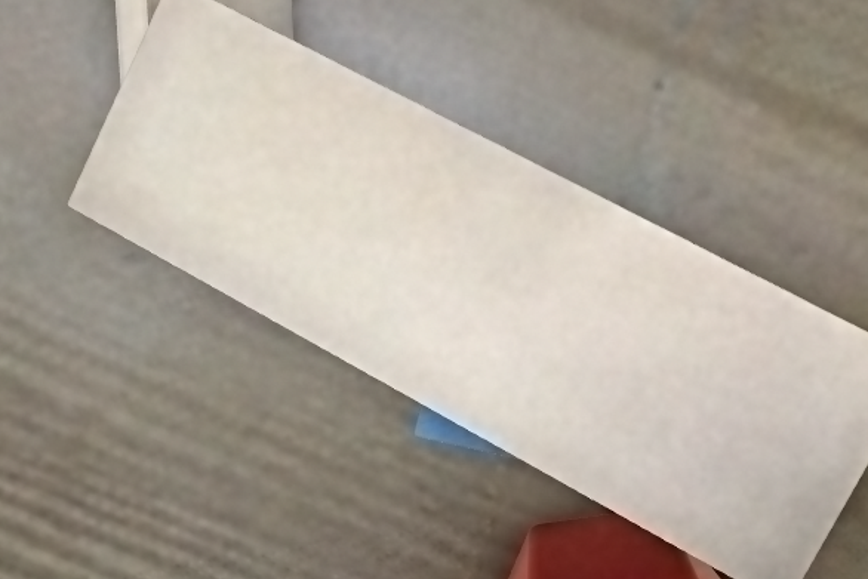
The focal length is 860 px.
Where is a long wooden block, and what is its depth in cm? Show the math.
Position in the image: (271, 209)
Edges: (115, 97), (855, 484)
Span in the image = sqrt((855 - 115)^2 + (484 - 97)^2) = 835 px
Real span: about 9.1 cm
Depth = focal length * real span / span in the image = 860 * 9.1 / 835 = 9.4 cm
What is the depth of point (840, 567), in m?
0.138
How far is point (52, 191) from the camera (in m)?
0.131
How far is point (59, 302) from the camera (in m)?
0.133
